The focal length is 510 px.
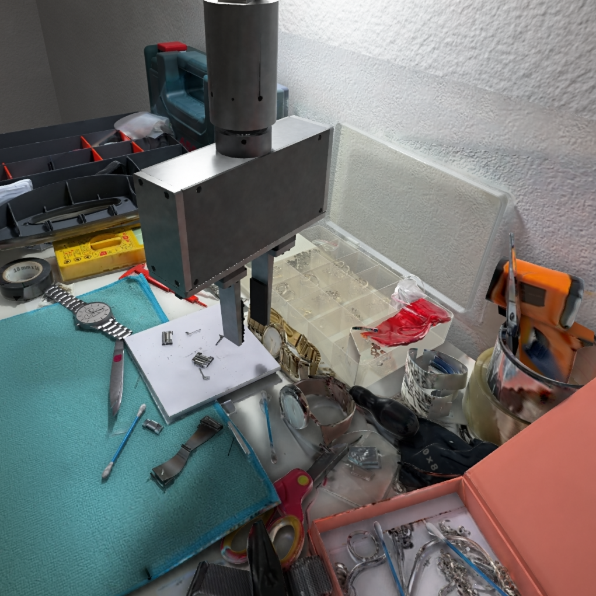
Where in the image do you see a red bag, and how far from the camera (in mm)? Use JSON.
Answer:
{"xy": [404, 333], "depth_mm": 514}

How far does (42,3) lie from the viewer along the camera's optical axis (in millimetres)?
1492

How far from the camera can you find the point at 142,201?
1.083 ft

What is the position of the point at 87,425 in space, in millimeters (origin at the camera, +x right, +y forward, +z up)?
(-184, 438, -111)

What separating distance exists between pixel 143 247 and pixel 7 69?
141.3 centimetres

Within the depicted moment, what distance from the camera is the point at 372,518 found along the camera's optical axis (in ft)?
1.284

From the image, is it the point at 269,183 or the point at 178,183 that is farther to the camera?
the point at 269,183

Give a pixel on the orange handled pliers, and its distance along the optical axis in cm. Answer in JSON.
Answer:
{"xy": [274, 588], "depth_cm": 33.7}

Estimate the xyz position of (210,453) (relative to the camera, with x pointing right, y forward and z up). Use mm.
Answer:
(-73, 423, -128)

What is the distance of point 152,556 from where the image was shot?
0.357 m

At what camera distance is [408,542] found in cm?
37.9

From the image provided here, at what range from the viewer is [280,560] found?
0.359 meters

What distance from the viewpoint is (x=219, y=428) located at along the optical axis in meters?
0.439

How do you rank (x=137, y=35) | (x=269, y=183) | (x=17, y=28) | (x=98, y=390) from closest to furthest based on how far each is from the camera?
(x=269, y=183), (x=98, y=390), (x=137, y=35), (x=17, y=28)

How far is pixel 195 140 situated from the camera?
72.4 centimetres

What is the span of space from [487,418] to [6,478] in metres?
0.394

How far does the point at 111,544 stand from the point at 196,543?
0.197 ft

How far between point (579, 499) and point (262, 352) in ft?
0.930

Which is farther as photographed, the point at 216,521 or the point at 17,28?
the point at 17,28

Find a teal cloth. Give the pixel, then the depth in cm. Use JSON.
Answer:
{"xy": [55, 408], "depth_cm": 45.0}
